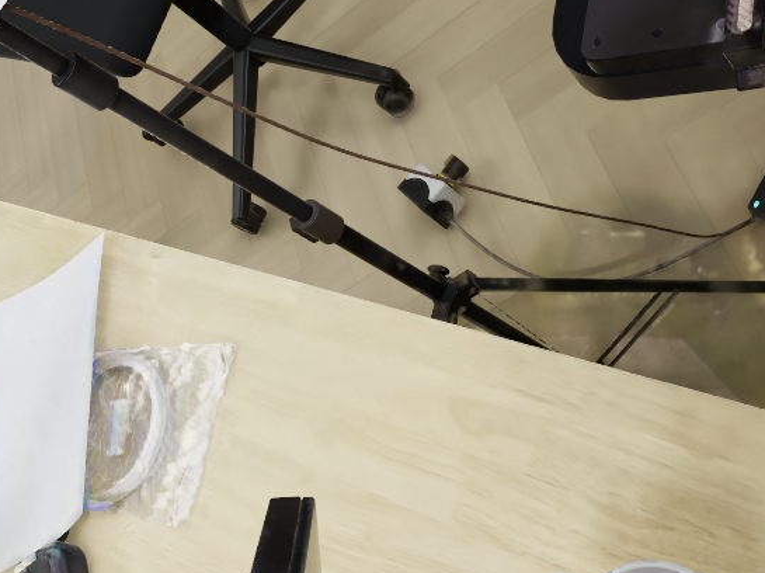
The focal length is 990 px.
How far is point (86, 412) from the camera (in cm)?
89.7
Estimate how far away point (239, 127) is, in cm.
180.1
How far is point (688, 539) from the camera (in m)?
0.596
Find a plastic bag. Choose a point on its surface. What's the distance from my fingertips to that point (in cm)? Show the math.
Where the fingertips would meet: at (570, 507), depth: about 17.1 cm
Plastic bag: at (148, 416), depth: about 85.5 cm
Ahead = object depth - fingertip depth = 85.5 - 17.1 = 68.4 cm
Right of the fingertips: about -25.3 cm
Down from the fingertips: about 2.8 cm
Straight-line distance = sqrt(ahead^2 + right^2 + down^2) = sqrt(68.4^2 + (-25.3)^2 + 2.8^2) = 73.0 cm
